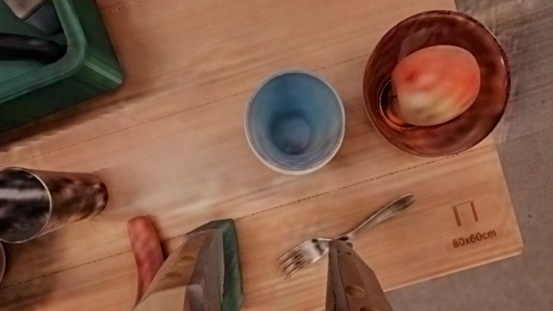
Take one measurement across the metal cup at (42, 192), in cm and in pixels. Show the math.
Physical size ≈ 6.3 cm
Edges: (42, 170), (42, 234)
Apparent size = 234 - 170 = 64 px
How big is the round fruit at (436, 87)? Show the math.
Physical size ≈ 7.5 cm
Edges: (423, 48), (447, 121)
Apparent size = √((447 - 423)² + (121 - 48)²) = 77 px
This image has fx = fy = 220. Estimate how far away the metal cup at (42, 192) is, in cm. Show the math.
Distance = focal length × physical size / apparent size = 220 × 6.3 / 64 = 21.7 cm
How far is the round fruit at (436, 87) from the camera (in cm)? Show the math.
Distance = focal length × physical size / apparent size = 220 × 7.5 / 77 = 21.4 cm
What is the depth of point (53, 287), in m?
0.294
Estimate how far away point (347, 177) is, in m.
0.288
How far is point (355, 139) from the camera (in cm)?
28.7
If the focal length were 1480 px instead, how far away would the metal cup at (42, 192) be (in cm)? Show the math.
Distance = focal length × physical size / apparent size = 1480 × 6.3 / 64 = 145.7 cm
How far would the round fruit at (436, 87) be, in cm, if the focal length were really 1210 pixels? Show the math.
Distance = focal length × physical size / apparent size = 1210 × 7.5 / 77 = 117.9 cm
